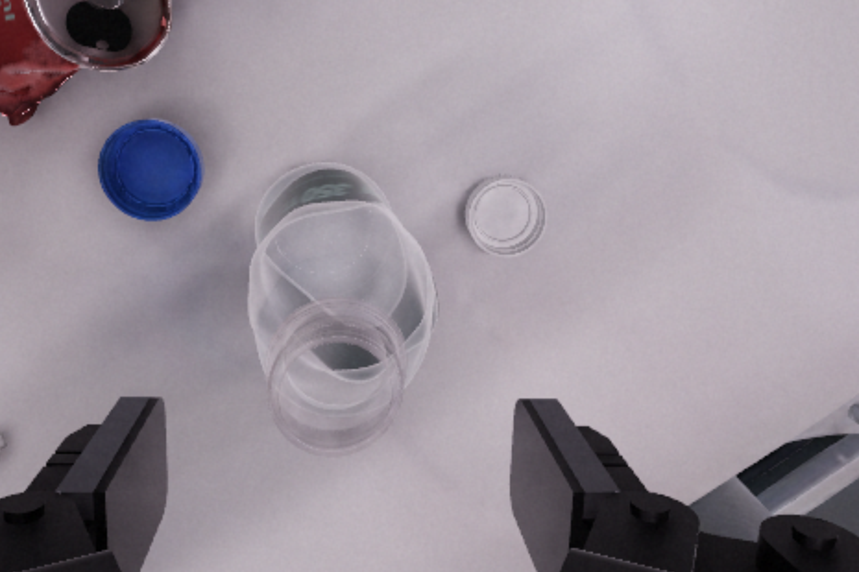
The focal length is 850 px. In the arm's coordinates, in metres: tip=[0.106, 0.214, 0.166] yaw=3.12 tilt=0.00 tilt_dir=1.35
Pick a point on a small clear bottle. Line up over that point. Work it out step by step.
Small clear bottle: at (337, 237)
Spot straight below the gripper: (340, 233)
Offset right in the picture ≈ -0.001 m
Offset up in the picture ≈ 0.025 m
Picture right, in the arm's axes = (cos(yaw), sin(yaw)) = (cos(3.12), sin(3.12)) = (-1.000, 0.022)
Picture up, in the arm's axes = (-sin(yaw), cos(yaw)) = (-0.022, -1.000)
Move = offset right * picture right + offset up * picture up = -0.001 * (-1.000, 0.022) + 0.025 * (-0.022, -1.000) = (0.000, -0.025) m
New position = tip + move = (0.106, 0.214) + (0.000, -0.025) = (0.106, 0.189) m
Length of the move = sqrt(0.000^2 + (-0.025)^2) = 0.025 m
Lined up before the move (within 0.02 m)? 0.025 >= 0.02, so no
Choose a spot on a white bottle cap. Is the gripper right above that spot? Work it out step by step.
White bottle cap: at (516, 222)
Spot straight below the gripper: (340, 233)
Offset right in the picture ≈ 0.073 m
Offset up in the picture ≈ 0.005 m
Picture right, in the arm's axes = (cos(yaw), sin(yaw)) = (cos(3.12), sin(3.12)) = (-1.000, 0.022)
Picture up, in the arm's axes = (-sin(yaw), cos(yaw)) = (-0.022, -1.000)
Move = offset right * picture right + offset up * picture up = 0.073 * (-1.000, 0.022) + 0.005 * (-0.022, -1.000) = (-0.073, -0.003) m
New position = tip + move = (0.106, 0.214) + (-0.073, -0.003) = (0.033, 0.211) m
Length of the move = sqrt((-0.073)^2 + (-0.003)^2) = 0.073 m
Lined up (within 0.02 m)? 0.073 >= 0.02, so no
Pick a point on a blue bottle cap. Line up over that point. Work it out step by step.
Blue bottle cap: at (130, 159)
Spot straight below the gripper: (340, 233)
Offset right in the picture ≈ -0.084 m
Offset up in the picture ≈ 0.028 m
Picture right, in the arm's axes = (cos(yaw), sin(yaw)) = (cos(3.12), sin(3.12)) = (-1.000, 0.022)
Picture up, in the arm's axes = (-sin(yaw), cos(yaw)) = (-0.022, -1.000)
Move = offset right * picture right + offset up * picture up = -0.084 * (-1.000, 0.022) + 0.028 * (-0.022, -1.000) = (0.083, -0.030) m
New position = tip + move = (0.106, 0.214) + (0.083, -0.030) = (0.189, 0.184) m
Length of the move = sqrt(0.083^2 + (-0.030)^2) = 0.088 m
Lined up before the move (within 0.02 m)? 0.088 >= 0.02, so no
